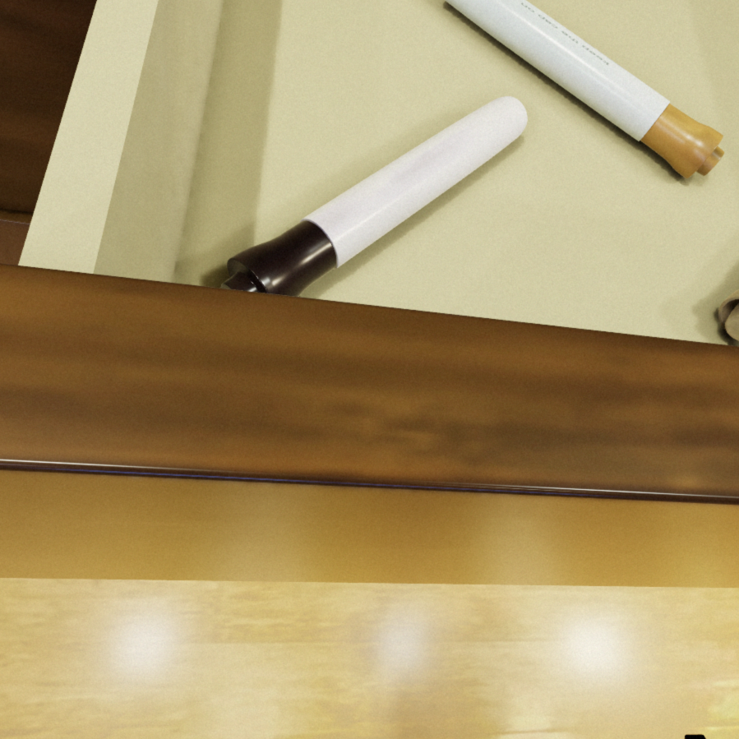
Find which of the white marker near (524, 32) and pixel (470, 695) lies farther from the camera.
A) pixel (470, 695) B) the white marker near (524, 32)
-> A
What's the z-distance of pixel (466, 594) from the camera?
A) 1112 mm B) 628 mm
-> A
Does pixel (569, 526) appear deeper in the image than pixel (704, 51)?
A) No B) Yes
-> A
